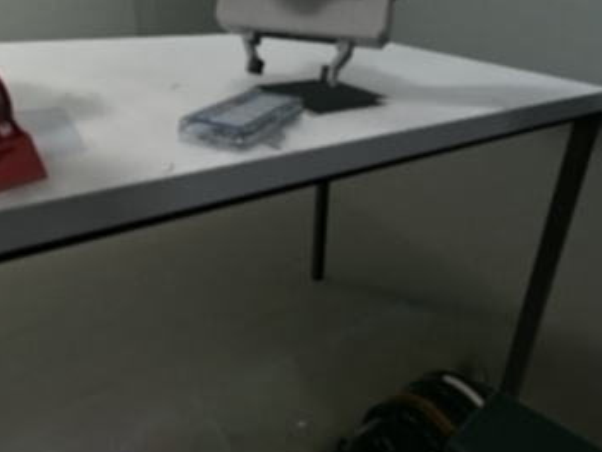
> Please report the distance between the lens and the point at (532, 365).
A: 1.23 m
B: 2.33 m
A
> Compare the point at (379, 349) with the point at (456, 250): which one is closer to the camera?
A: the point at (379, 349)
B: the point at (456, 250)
A
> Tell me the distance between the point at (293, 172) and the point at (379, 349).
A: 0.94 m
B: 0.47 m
A
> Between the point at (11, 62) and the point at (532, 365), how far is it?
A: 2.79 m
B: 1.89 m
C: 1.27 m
C
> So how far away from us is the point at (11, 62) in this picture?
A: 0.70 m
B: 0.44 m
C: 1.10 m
A
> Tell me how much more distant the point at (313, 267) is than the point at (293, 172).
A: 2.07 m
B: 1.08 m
B
